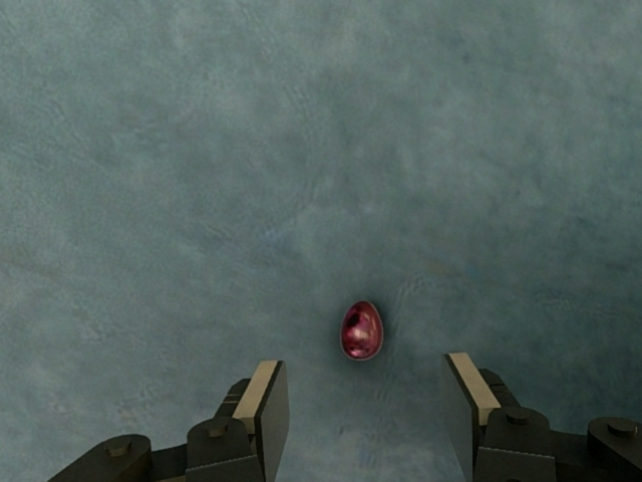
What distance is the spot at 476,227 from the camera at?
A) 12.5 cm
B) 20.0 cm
B

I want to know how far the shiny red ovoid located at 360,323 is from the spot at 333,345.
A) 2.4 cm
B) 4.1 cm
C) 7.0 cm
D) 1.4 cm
A

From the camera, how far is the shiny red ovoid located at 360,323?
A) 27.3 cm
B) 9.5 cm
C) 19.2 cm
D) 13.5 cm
C

